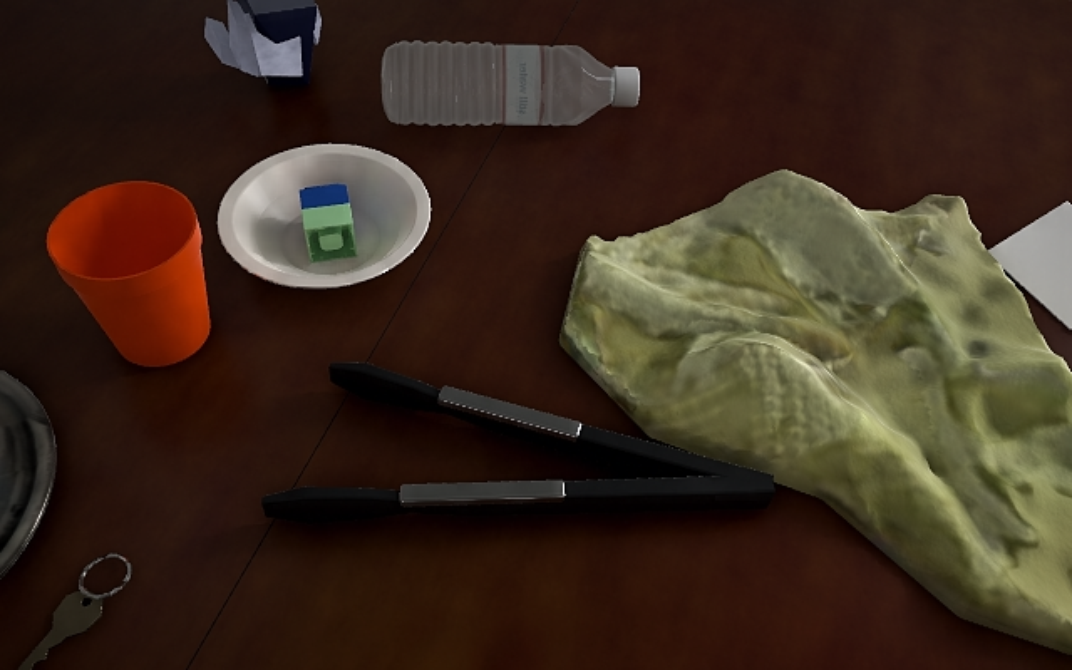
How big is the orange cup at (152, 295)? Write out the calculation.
Physical size ≈ 11.0 cm
Opposite edges: (99, 187), (184, 358)
Apparent size = √((184 - 99)² + (358 - 187)²) = 191 px
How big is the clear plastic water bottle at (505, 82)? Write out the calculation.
Physical size ≈ 17.4 cm
Opposite edges: (381, 82), (614, 82)
Apparent size = 614 - 381 = 233 px
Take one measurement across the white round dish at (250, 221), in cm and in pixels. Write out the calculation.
Physical size ≈ 13.9 cm
Opposite edges: (217, 216), (430, 216)
Apparent size = 430 - 217 = 213 px
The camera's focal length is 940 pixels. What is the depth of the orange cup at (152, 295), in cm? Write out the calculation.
Distance from the camera = focal length × physical size / apparent size = 940 × 11.0 / 191 = 54.1 cm
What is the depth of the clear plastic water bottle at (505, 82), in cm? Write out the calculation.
Distance from the camera = focal length × physical size / apparent size = 940 × 17.4 / 233 = 70.2 cm
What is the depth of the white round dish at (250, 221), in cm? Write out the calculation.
Distance from the camera = focal length × physical size / apparent size = 940 × 13.9 / 213 = 61.3 cm
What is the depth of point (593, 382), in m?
0.582
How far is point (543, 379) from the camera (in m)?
0.581
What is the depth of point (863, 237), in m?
0.630
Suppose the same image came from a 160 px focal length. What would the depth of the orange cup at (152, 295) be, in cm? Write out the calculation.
Distance from the camera = focal length × physical size / apparent size = 160 × 11.0 / 191 = 9.2 cm
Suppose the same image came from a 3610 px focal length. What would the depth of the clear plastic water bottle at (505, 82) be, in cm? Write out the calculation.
Distance from the camera = focal length × physical size / apparent size = 3610 × 17.4 / 233 = 269.6 cm
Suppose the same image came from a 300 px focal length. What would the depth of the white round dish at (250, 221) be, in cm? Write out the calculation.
Distance from the camera = focal length × physical size / apparent size = 300 × 13.9 / 213 = 19.6 cm
